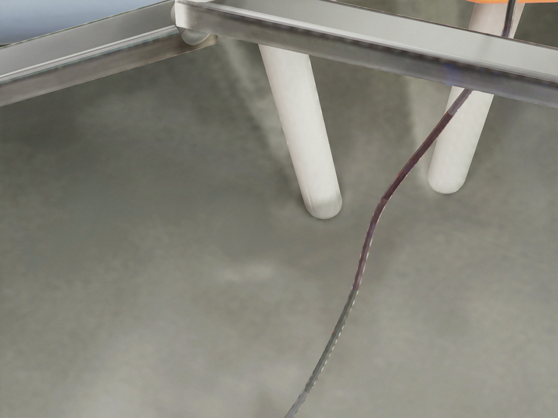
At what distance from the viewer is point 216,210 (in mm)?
2296

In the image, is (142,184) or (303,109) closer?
(303,109)

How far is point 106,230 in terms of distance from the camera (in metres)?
2.284

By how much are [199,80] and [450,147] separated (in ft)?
1.003

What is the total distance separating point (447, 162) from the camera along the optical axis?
2.269 m

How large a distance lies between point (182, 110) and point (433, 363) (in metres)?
0.408

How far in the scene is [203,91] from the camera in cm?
238.2

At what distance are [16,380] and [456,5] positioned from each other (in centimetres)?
66.1

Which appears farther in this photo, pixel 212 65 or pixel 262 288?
pixel 212 65

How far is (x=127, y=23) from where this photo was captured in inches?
40.72

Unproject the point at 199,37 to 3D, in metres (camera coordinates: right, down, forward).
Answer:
(-0.037, -0.081, 1.034)

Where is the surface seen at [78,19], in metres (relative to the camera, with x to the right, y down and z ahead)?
(-0.175, -0.166, 1.916)

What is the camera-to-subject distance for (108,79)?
239.2 cm

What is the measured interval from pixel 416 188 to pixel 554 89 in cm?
132.7

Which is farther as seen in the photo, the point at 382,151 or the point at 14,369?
the point at 382,151

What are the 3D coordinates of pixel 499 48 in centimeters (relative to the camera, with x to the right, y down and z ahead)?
(9.9, -7.3, 98.9)

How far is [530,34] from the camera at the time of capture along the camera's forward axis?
7.944 ft

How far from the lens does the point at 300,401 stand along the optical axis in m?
1.222

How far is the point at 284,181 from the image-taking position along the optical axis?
2316mm

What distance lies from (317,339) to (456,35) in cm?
123.5

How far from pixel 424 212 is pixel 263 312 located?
206 mm
